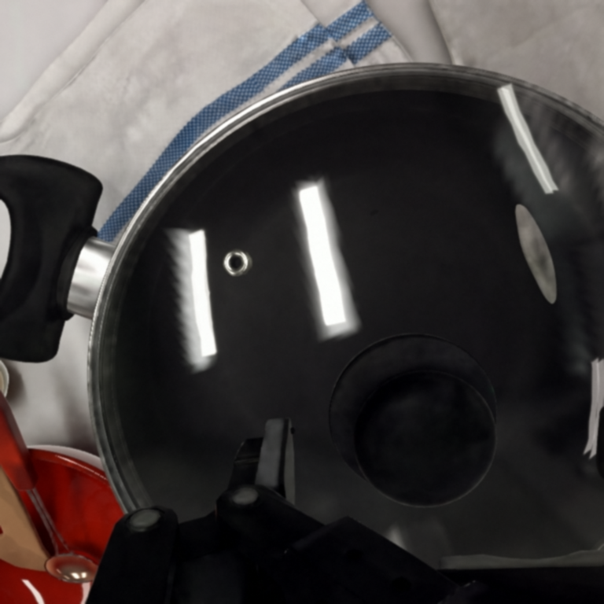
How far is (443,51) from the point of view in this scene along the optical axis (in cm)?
29.1

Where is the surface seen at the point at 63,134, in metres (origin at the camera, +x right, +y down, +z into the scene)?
(-0.128, -0.090, 0.291)

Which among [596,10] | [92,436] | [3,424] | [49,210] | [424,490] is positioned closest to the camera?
[424,490]

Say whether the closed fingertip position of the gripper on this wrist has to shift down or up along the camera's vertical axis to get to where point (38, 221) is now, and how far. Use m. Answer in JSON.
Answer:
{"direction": "up", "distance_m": 0.067}

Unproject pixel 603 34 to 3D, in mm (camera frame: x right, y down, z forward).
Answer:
(156, -139, 282)

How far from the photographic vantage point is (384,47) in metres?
0.285

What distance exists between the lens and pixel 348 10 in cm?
28.0

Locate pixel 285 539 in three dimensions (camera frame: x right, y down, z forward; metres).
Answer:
(-0.003, 0.040, 0.093)

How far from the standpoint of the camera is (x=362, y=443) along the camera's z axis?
16.9 cm

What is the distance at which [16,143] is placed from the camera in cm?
29.1

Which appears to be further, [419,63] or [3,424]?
[3,424]

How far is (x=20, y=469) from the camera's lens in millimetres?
272

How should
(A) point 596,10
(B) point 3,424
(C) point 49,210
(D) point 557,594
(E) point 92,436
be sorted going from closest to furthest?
1. (D) point 557,594
2. (C) point 49,210
3. (B) point 3,424
4. (A) point 596,10
5. (E) point 92,436

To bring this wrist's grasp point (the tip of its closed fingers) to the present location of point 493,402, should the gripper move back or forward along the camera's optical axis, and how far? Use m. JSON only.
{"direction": "forward", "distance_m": 0.026}

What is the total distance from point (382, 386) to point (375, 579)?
0.097 metres

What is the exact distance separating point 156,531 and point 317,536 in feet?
0.102

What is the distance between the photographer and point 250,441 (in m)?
0.140

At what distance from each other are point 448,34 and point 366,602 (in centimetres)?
28.3

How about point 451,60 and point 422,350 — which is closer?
point 422,350

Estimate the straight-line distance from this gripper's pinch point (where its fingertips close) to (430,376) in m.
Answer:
0.015

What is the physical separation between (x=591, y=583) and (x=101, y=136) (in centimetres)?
29.0

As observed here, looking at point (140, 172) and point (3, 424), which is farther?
point (140, 172)

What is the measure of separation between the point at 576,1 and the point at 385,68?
6.37 inches

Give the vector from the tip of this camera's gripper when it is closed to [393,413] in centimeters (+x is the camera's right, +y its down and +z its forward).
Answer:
(-1.2, -0.3, 0.1)

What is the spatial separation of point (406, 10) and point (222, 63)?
101 mm

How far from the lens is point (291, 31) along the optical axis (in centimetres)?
28.1

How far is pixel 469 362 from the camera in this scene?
18.6 cm
